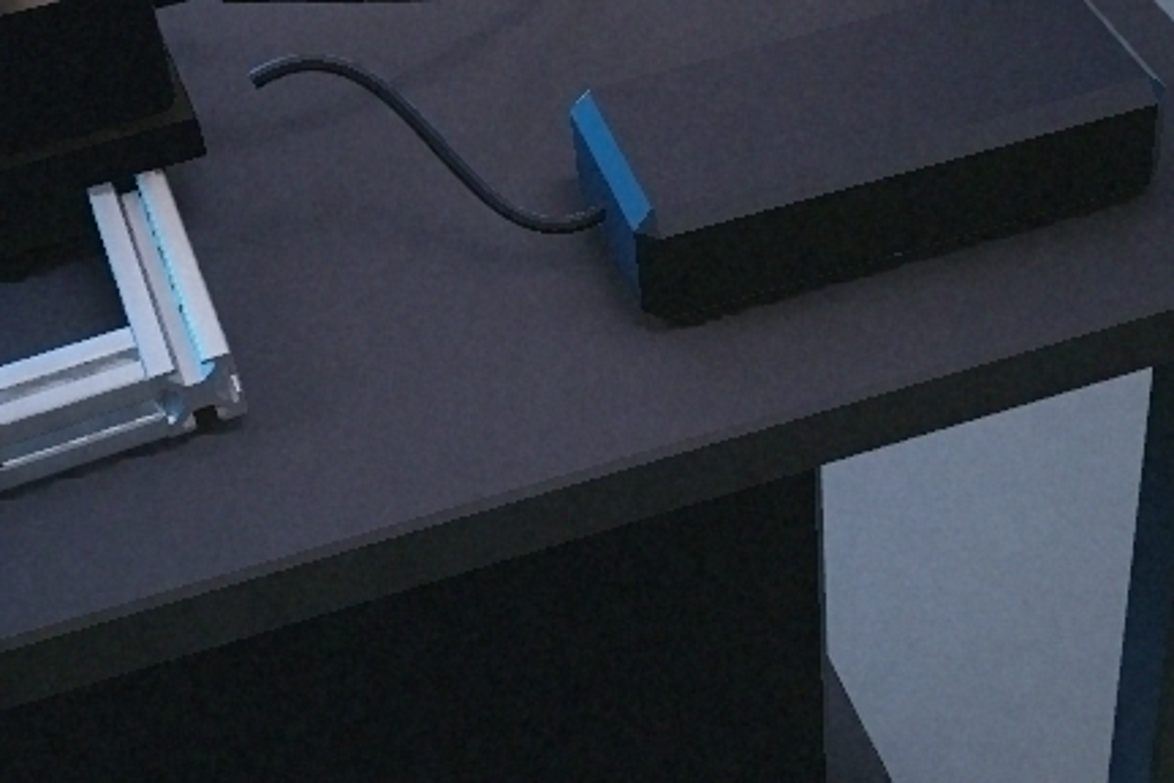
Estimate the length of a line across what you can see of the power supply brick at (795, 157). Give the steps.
Real size ≈ 14.0 cm
Edges: (606, 210), (1143, 61)
Size in the image = √((1143 - 606)² + (210 - 61)²) = 557 px
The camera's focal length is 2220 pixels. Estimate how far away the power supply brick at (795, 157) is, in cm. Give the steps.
Distance = focal length × real size / size in the image = 2220 × 14.0 / 557 = 55.8 cm
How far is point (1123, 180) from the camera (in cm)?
56.2
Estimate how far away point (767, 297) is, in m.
0.551
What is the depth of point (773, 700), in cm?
99.3
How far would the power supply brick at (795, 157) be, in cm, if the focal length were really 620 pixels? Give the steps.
Distance = focal length × real size / size in the image = 620 × 14.0 / 557 = 15.6 cm
